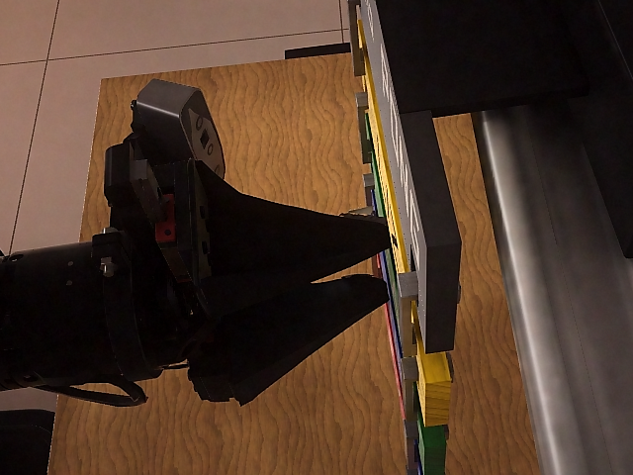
Guess how far the spot at pixel column 115, row 87 is from the lens. (in millimetres) Don't use digits.
Seven hundred thirty-four millimetres
How much more distant than the spot at pixel column 537, row 311 is the spot at pixel column 395, row 222, in millimetres? Don't use digits.
One hundred millimetres
how far away is the spot at pixel column 381, row 449 from the camera in this shot
(in millimetres) Don't use digits.
Five hundred thirty millimetres
Which has the lower depth value, the spot at pixel column 274, row 194 or the spot at pixel column 444, row 81?
The spot at pixel column 444, row 81
Find the distance between the spot at pixel column 209, row 58 and the camera. (in millimetres) Don't use digits.
One thousand six hundred forty-seven millimetres
